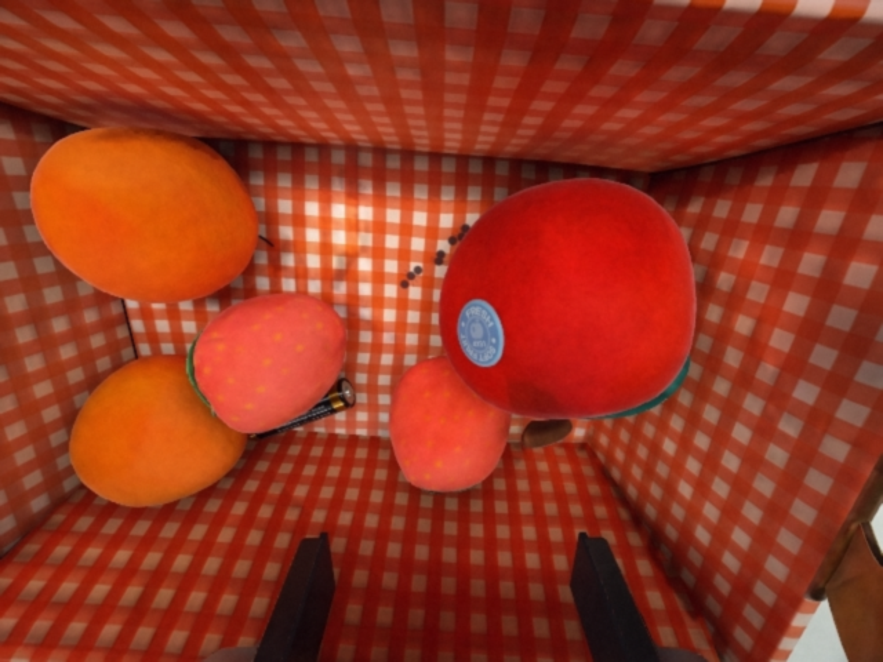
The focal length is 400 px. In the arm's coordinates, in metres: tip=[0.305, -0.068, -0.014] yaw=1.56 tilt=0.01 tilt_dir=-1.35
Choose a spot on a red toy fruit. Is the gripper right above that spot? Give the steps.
Red toy fruit: at (578, 262)
Spot straight below the gripper: (450, 468)
Error right in the picture ≈ 0.031 m
Error up in the picture ≈ 0.080 m
Picture right, in the arm's axes = (cos(yaw), sin(yaw)) = (cos(1.56), sin(1.56)) = (0.011, 1.000)
Picture up, in the arm's axes = (-sin(yaw), cos(yaw)) = (-1.000, 0.011)
Move = error right × picture right + error up × picture up = 0.031 × (0.011, 1.000) + 0.080 × (-1.000, 0.011) = (-0.080, 0.032) m
New position = tip + move = (0.305, -0.068) + (-0.080, 0.032) = (0.225, -0.036) m
Distance to move = √((-0.080)² + 0.032²) = 0.086 m
Lined up (within 0.02 m)? 0.086 ≥ 0.02, so no
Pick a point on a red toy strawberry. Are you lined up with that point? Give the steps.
Red toy strawberry: at (275, 367)
Spot straight below the gripper: (450, 468)
Error right in the picture ≈ -0.058 m
Error up in the picture ≈ 0.041 m
Picture right, in the arm's axes = (cos(yaw), sin(yaw)) = (cos(1.56), sin(1.56)) = (0.011, 1.000)
Picture up, in the arm's axes = (-sin(yaw), cos(yaw)) = (-1.000, 0.011)
Move = error right × picture right + error up × picture up = -0.058 × (0.011, 1.000) + 0.041 × (-1.000, 0.011) = (-0.042, -0.058) m
New position = tip + move = (0.305, -0.068) + (-0.042, -0.058) = (0.263, -0.126) m
Distance to move = √((-0.042)² + (-0.058)²) = 0.072 m
Lined up (within 0.02 m)? 0.072 ≥ 0.02, so no
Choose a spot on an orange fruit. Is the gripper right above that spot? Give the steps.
Orange fruit: at (167, 247)
Spot straight below the gripper: (450, 468)
Error right in the picture ≈ -0.084 m
Error up in the picture ≈ 0.081 m
Picture right, in the arm's axes = (cos(yaw), sin(yaw)) = (cos(1.56), sin(1.56)) = (0.011, 1.000)
Picture up, in the arm's axes = (-sin(yaw), cos(yaw)) = (-1.000, 0.011)
Move = error right × picture right + error up × picture up = -0.084 × (0.011, 1.000) + 0.081 × (-1.000, 0.011) = (-0.082, -0.083) m
New position = tip + move = (0.305, -0.068) + (-0.082, -0.083) = (0.223, -0.151) m
Distance to move = √((-0.082)² + (-0.083)²) = 0.117 m
Lined up (within 0.02 m)? 0.117 ≥ 0.02, so no
